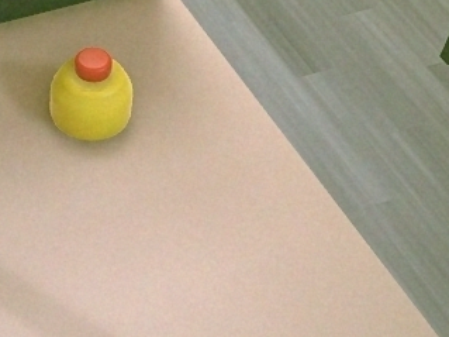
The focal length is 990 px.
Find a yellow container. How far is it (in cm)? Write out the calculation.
Location: (92, 92)
Endpoints: (91, 46), (91, 141)
Size in pixels = 141 - 46 = 95 px
True size ≈ 7.0 cm
Distance from the camera = focal length × true size / size in pixels = 990 × 7.0 / 95 = 72.9 cm
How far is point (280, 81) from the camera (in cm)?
194.4
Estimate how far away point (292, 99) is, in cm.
191.3
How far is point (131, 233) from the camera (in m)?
0.685
